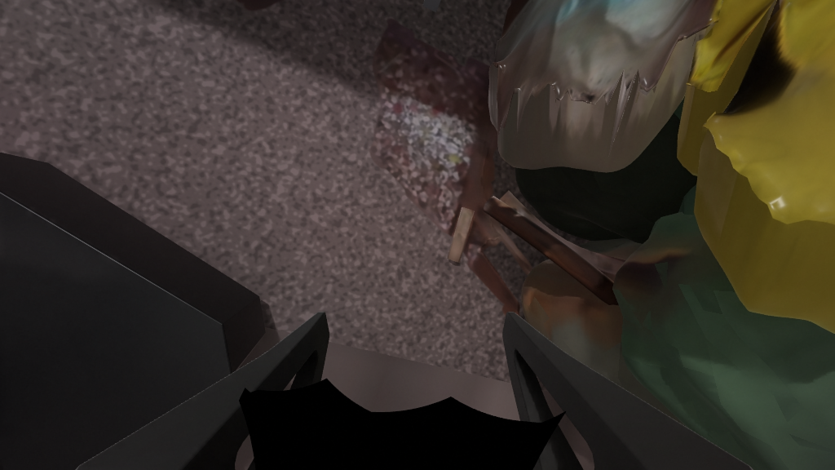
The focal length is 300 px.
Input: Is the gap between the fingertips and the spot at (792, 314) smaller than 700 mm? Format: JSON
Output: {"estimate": true}
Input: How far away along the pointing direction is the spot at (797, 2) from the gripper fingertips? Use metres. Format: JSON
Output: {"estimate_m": 0.173}
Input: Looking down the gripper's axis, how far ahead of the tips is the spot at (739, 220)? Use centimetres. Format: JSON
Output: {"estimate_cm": 12.8}
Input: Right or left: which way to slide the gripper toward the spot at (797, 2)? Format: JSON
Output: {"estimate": "right"}
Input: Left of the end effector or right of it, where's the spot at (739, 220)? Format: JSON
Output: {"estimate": "right"}
